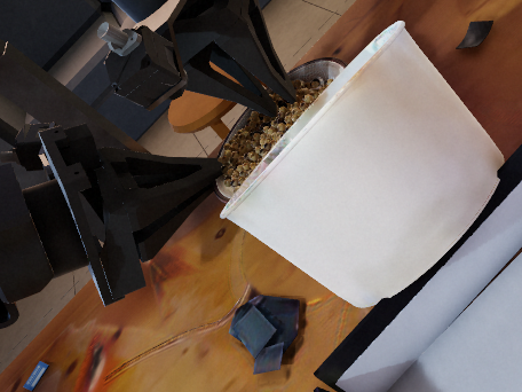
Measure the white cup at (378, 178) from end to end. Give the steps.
Actual span ≈ 9.9 cm
Edges: (298, 266), (456, 94)
Span in pixels = sqrt((456 - 298)^2 + (266 - 94)^2) = 234 px
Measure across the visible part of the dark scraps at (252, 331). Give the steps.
Actual span ≈ 1.9 cm
Edges: (242, 341), (266, 319)
Span in pixels = sqrt((266 - 242)^2 + (341 - 319)^2) = 33 px
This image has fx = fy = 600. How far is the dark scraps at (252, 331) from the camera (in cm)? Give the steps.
Depth = focal length * actual span / span in pixels = 600 * 1.9 / 33 = 34.5 cm
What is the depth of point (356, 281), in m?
0.248
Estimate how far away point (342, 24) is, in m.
0.515
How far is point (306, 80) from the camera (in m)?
0.419
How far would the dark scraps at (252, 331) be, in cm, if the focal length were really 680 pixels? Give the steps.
Depth = focal length * actual span / span in pixels = 680 * 1.9 / 33 = 39.2 cm
